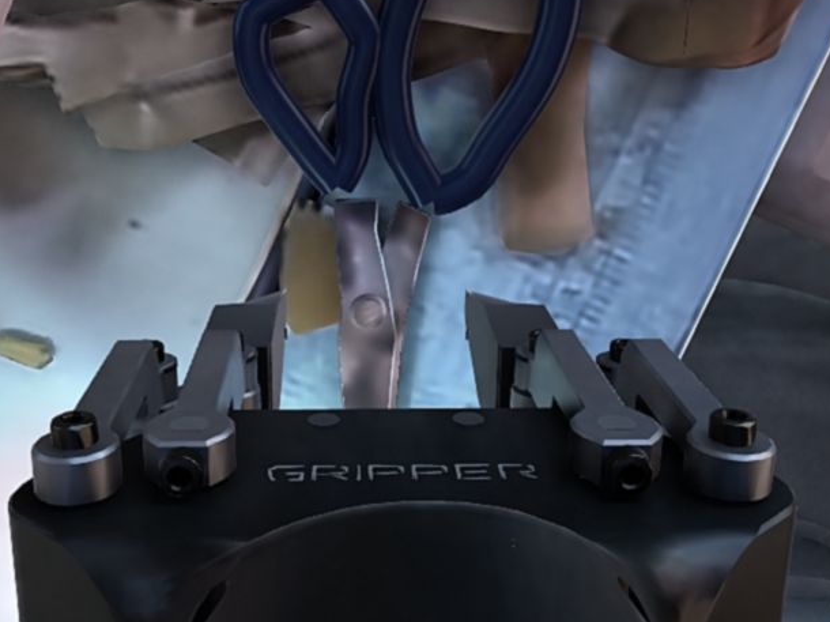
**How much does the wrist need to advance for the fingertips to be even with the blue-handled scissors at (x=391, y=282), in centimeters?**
Estimated 3.6 centimeters.

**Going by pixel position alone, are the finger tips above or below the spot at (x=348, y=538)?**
The finger tips appear above the spot at (x=348, y=538) in the picture.

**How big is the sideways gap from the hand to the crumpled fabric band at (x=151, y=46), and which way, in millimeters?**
It comes to 54 millimeters to the left.

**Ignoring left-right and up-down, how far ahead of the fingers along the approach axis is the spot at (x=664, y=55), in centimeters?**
About 3.8 centimeters, forward only.

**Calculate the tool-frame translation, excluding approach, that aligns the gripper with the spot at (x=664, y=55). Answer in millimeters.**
You'd move 75 millimeters to the right and 53 millimeters up.

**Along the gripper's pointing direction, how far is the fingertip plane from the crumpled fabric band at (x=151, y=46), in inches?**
1.4 inches.

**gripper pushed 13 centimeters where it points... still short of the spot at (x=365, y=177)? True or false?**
False.

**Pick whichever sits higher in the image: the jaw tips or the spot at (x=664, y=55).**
The spot at (x=664, y=55) is higher in the image.

